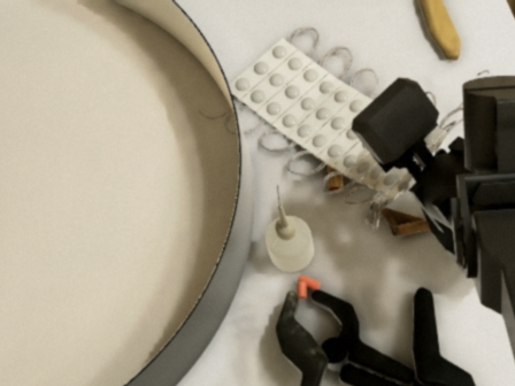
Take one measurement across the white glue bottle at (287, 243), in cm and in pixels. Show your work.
True span ≈ 4.0 cm
Edges: (267, 250), (311, 237)
Span in the image = √((311 − 267)² + (250 − 237)²) = 46 px
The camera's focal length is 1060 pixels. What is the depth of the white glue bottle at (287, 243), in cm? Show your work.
Depth = focal length × true span / span in the image = 1060 × 4.0 / 46 = 92.2 cm
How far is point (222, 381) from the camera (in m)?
0.941
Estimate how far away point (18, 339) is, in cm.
95.0
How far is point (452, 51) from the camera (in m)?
1.038
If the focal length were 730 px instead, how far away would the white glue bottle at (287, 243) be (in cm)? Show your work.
Depth = focal length × true span / span in the image = 730 × 4.0 / 46 = 63.5 cm
